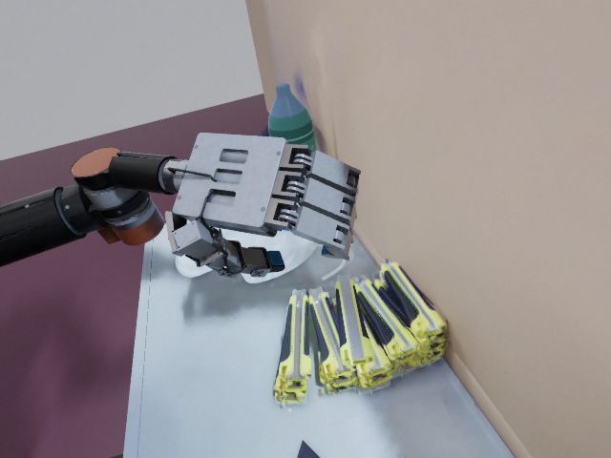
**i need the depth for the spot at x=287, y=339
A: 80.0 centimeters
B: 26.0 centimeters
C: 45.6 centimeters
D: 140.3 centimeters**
C

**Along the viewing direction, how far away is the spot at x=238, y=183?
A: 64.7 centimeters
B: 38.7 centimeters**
B

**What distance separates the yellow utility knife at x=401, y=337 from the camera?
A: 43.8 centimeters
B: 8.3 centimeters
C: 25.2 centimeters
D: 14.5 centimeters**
A

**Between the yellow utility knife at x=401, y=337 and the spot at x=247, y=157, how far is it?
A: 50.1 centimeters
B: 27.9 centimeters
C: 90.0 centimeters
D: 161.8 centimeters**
B

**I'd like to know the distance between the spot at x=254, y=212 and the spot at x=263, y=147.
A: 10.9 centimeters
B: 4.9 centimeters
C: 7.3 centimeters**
C

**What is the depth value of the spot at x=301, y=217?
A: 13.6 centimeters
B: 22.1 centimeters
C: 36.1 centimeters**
C

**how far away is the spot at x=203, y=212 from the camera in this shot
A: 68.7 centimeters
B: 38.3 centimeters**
B

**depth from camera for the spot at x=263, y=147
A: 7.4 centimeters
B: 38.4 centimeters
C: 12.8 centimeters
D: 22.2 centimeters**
B

